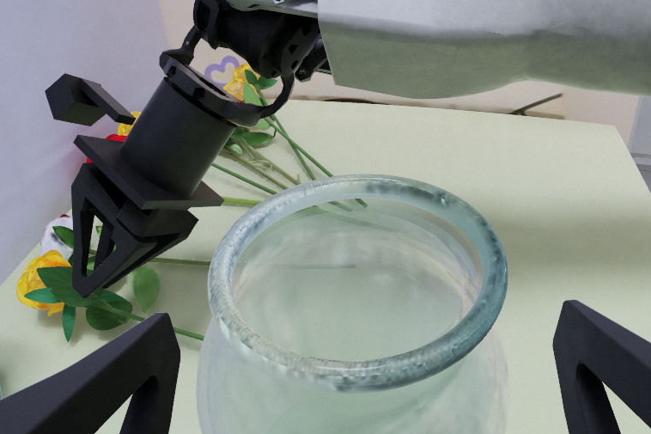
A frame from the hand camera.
Q1. Report the horizontal and vertical correction that brings the gripper in line with pixel column 431, row 68. (Unit: cm) Round it. Return JSON. Positive means right and up.
A1. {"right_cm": 4, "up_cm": 1}

Q2. Is the yellow rose at column 48, row 284 beyond where the jaws end up after a 30 centimeters advance along their pointing direction? Return JSON.
A2. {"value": false}

Q3. The gripper should point straight at pixel column 427, row 21. How far must it move in each in-plane direction? (Unit: cm) Round it. Return JSON. Use signs: + is right and up.
A3. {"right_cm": 3, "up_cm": 4}

Q4. How far forward of the tool tip is pixel column 427, row 21, along the tool axis? (Unit: cm) Round it. Return JSON.
A4. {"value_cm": 18}

